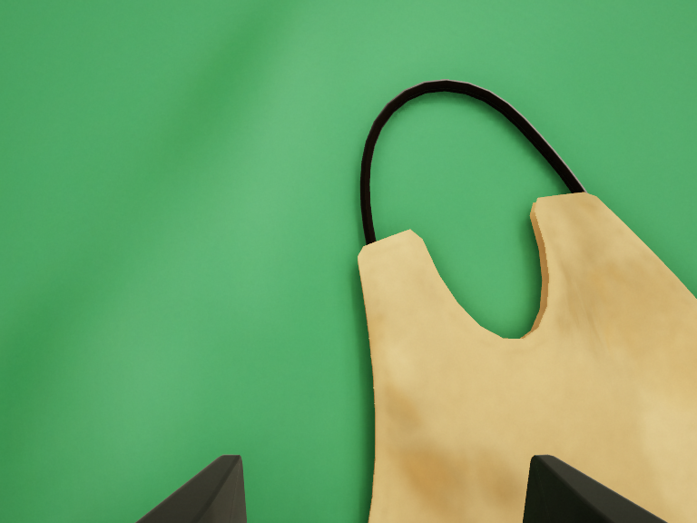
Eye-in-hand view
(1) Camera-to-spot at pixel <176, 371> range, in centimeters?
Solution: The depth is 13.3 centimeters.
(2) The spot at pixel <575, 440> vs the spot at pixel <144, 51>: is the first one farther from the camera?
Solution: no
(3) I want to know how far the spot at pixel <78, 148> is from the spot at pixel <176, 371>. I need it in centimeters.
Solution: Roughly 6.4 centimeters.
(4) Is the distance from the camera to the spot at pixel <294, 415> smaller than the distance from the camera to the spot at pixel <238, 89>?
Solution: yes
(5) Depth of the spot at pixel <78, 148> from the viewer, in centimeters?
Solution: 14.7 centimeters or so.
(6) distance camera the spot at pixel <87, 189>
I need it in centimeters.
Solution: Close to 14.4 centimeters.
